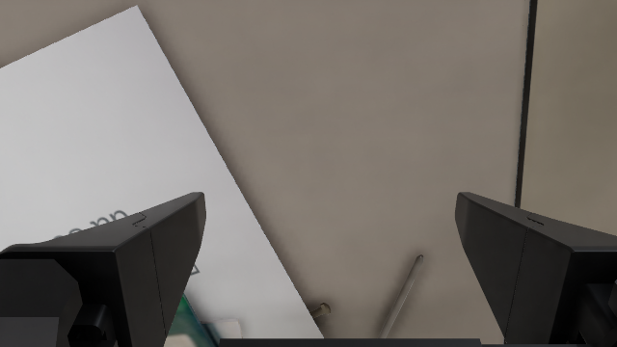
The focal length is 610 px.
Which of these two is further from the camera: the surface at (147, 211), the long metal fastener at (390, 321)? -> The long metal fastener at (390, 321)
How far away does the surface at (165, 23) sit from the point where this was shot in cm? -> 25.9 cm
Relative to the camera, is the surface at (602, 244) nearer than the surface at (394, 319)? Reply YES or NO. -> YES
